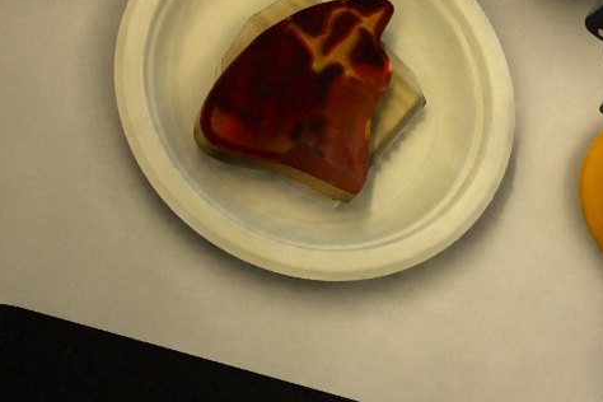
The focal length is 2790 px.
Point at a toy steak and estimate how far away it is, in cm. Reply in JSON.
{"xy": [288, 87], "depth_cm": 101.8}
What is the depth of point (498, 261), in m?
1.045
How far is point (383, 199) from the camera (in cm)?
103.4
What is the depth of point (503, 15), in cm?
109.0
